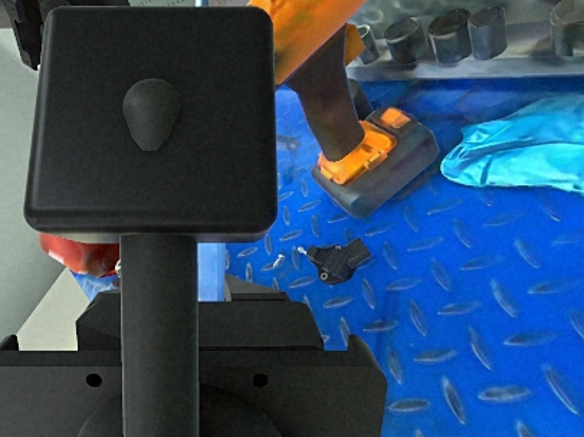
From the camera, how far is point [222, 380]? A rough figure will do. 9 cm
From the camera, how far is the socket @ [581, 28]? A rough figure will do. 32 cm
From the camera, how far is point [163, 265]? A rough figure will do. 6 cm
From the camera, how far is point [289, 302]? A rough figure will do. 11 cm
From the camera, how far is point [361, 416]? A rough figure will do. 10 cm
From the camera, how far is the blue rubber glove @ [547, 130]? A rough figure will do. 34 cm
